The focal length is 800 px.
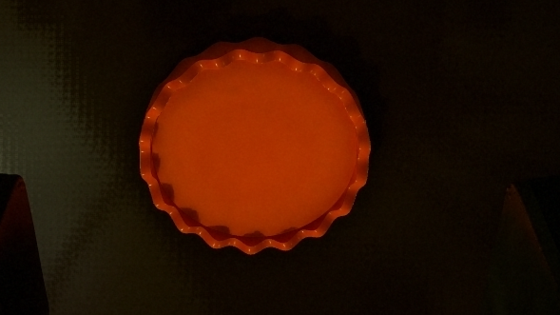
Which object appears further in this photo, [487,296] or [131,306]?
[131,306]

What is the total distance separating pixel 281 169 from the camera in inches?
4.48

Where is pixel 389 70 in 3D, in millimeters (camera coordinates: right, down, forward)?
(15, -12, 110)

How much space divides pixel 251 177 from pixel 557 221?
5.0 centimetres

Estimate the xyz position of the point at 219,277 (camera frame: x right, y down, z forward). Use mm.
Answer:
(-10, 19, 128)

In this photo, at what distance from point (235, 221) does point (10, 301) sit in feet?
0.150

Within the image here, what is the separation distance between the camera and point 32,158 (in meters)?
0.116

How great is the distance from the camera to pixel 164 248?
12.5cm

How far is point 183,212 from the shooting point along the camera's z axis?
0.383ft

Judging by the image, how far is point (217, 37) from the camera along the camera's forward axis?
0.107 metres

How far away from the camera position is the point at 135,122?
0.113 metres

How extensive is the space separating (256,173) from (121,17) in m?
0.028

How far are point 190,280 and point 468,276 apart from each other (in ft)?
0.145

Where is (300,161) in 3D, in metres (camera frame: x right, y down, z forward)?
(0.003, 0.001, 0.113)

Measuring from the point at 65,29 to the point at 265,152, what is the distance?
1.25 inches

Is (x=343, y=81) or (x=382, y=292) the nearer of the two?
(x=343, y=81)

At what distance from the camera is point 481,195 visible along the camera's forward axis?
12.1cm

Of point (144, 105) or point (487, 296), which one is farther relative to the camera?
point (144, 105)

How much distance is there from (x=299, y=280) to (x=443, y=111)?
3.6 centimetres

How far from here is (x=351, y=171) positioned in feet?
0.374

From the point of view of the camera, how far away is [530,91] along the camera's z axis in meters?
0.112
